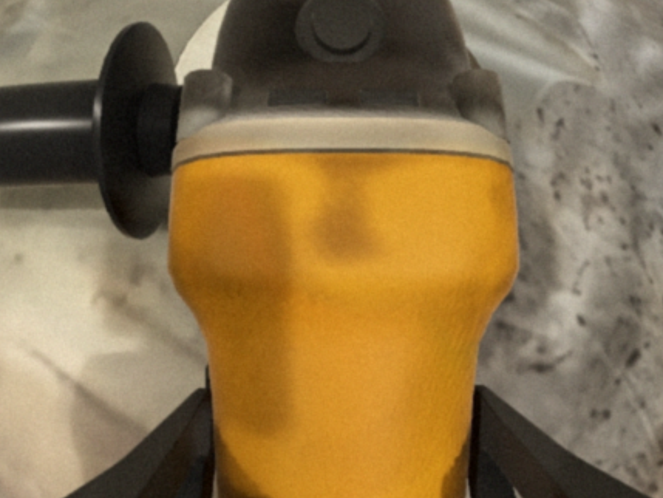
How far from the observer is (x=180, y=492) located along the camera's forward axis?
3.24 inches

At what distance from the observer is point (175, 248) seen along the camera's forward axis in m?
0.075

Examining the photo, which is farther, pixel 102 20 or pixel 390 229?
pixel 102 20

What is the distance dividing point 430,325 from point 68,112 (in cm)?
9.7

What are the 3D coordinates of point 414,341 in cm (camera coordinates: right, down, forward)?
(1.4, 1.5, 7.3)

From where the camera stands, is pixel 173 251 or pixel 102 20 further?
pixel 102 20

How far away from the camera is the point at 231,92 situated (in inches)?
3.26

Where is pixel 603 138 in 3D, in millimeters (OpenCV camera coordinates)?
(139, -55, 199)

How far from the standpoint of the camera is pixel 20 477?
14.6 cm

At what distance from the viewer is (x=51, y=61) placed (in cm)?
19.6

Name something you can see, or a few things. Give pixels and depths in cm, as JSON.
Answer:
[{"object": "yellow angle grinder", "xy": [325, 90], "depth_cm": 7.9}]

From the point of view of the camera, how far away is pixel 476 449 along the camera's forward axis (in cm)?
9.0

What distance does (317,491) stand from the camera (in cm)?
6.9

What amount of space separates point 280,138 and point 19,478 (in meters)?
0.187

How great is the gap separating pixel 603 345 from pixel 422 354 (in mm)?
146

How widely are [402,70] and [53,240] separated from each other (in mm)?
165

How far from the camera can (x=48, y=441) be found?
5.97 inches

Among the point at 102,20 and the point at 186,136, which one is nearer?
the point at 186,136
